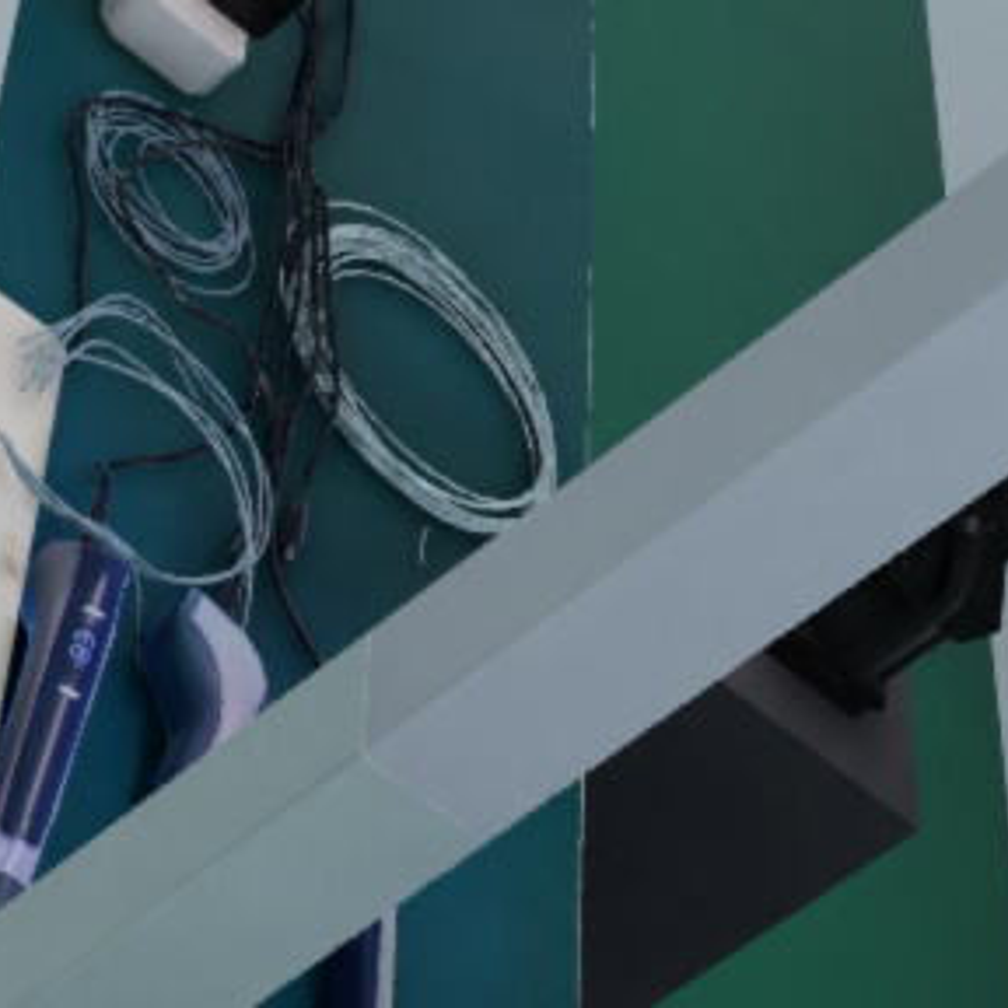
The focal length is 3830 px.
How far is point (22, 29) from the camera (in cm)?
149.9
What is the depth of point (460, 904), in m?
1.398
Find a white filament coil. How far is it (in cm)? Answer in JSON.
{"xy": [376, 246], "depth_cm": 161.2}
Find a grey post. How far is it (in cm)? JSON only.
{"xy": [866, 376], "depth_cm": 79.1}
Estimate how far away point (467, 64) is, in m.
1.778
